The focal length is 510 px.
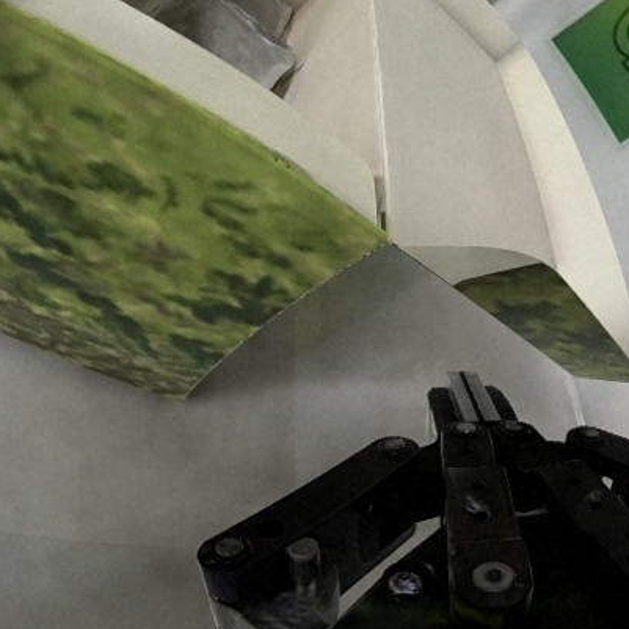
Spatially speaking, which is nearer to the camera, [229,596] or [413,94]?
[229,596]

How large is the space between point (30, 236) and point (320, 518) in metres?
0.10

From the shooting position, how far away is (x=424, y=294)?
1.114 ft

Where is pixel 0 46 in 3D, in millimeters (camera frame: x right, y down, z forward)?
(-59, -48, 72)

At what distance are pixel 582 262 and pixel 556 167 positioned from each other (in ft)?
0.21

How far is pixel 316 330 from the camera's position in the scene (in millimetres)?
260

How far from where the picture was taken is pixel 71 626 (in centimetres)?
13.0

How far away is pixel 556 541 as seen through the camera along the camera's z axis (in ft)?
0.26

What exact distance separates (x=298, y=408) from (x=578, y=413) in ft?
1.04

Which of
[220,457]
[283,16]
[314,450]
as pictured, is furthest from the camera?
[283,16]

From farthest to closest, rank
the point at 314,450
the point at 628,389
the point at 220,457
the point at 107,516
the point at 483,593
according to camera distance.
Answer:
the point at 628,389 > the point at 314,450 > the point at 220,457 > the point at 107,516 > the point at 483,593

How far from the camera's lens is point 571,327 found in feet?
0.45

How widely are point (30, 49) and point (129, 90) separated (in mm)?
21

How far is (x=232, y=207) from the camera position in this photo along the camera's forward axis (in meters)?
0.11

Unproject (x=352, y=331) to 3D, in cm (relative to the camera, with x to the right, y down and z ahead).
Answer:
(2.0, 0.9, 27.7)

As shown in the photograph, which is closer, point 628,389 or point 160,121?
point 160,121

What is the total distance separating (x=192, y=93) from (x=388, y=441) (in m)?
0.09

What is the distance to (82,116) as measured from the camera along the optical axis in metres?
0.09

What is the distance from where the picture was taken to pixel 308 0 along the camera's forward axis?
285mm

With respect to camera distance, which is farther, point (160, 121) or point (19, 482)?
point (19, 482)

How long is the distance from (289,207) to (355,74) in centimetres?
8.8

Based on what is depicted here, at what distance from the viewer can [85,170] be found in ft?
0.32

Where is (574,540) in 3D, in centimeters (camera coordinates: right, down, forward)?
(4.4, 4.0, 7.4)
